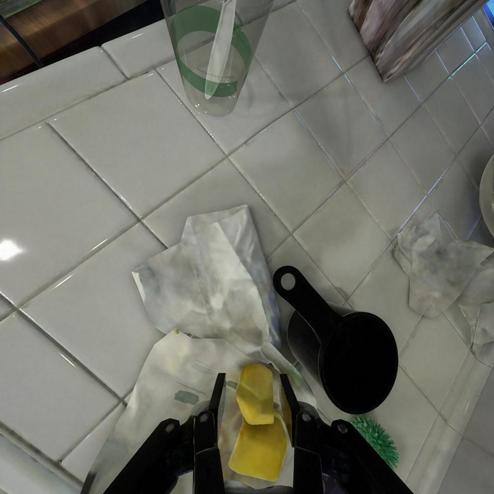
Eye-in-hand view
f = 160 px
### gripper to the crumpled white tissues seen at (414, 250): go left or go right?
Right

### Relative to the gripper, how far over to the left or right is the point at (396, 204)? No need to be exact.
Right 21 centimetres

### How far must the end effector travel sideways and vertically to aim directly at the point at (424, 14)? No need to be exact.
Right 20 centimetres, up 40 centimetres

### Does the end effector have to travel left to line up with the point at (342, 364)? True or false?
False

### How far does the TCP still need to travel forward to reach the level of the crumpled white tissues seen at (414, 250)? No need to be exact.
8 centimetres

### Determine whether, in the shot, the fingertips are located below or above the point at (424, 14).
Below

